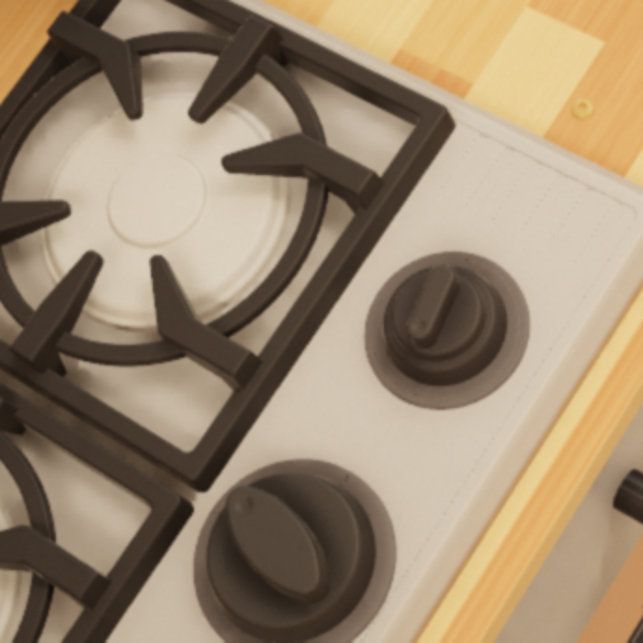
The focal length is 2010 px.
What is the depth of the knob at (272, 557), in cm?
55.0
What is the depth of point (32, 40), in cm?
66.9
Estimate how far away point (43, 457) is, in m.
0.59
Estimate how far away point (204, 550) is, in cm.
56.7
